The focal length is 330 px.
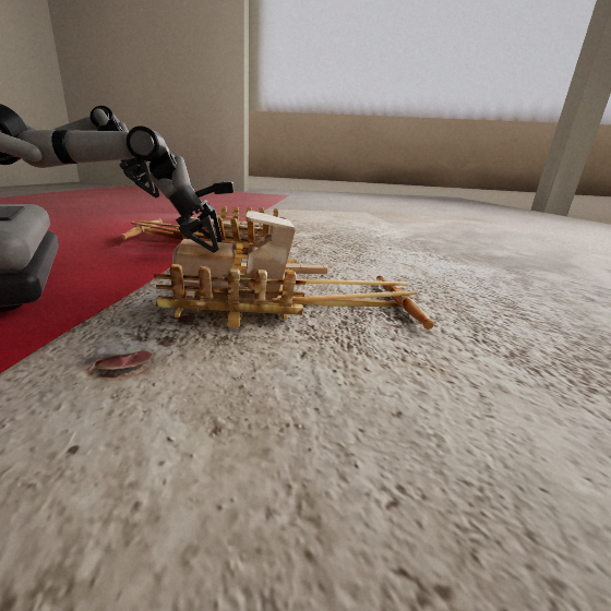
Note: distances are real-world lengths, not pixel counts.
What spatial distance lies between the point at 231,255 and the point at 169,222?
1.18 metres

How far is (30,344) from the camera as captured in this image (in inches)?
23.12

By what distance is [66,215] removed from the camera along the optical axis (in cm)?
177.6

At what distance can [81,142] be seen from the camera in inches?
24.21

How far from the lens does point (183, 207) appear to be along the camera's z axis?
2.250ft

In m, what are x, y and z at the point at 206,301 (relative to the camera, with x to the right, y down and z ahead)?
(-0.216, -0.009, 0.698)

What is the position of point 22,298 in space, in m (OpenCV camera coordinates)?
(-0.585, -0.015, 0.644)

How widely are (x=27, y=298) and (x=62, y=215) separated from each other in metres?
1.47

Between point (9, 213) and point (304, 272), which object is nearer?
point (9, 213)

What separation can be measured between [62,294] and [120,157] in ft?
1.30

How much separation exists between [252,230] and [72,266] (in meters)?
0.60

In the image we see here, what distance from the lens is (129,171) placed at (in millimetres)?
883

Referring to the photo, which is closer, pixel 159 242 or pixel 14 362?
pixel 14 362

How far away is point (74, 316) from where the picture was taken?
69.6 centimetres

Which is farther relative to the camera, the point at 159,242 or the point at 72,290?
the point at 159,242

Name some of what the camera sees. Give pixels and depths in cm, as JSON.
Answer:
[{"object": "yellow wooden toy cart", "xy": [236, 301], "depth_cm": 70.6}]

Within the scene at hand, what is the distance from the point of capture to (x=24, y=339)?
599 millimetres

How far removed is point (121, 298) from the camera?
80.9 cm
